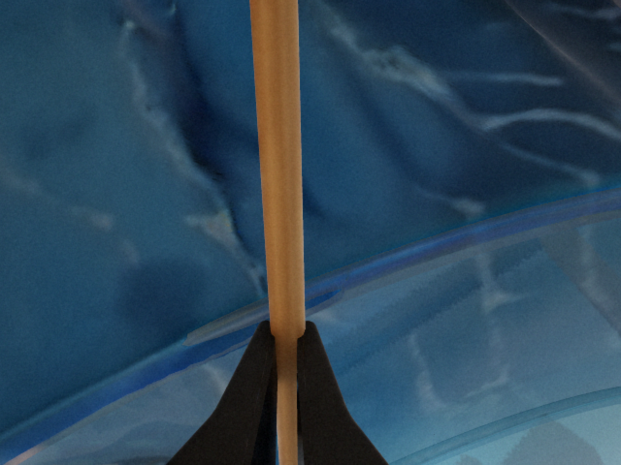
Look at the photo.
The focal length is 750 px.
sensor-to-spot at pixel (x=581, y=272) distance: 46.8 centimeters
the spot at pixel (x=618, y=246) behind the spot at pixel (x=174, y=441) (depth): 6.6 centimeters
viewer distance to the spot at pixel (x=292, y=439): 15.1 centimeters
the spot at pixel (x=538, y=366) depth value: 54.3 centimeters
range the spot at pixel (x=402, y=307) to the spot at pixel (x=581, y=272): 13.7 centimeters
